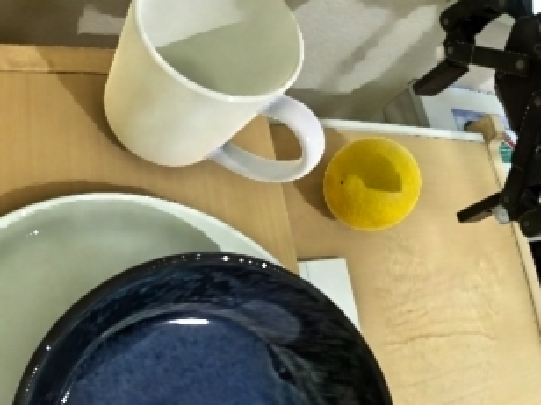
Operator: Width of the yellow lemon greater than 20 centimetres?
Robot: no
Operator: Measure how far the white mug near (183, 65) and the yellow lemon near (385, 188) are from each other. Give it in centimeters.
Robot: roughly 15.9 centimetres
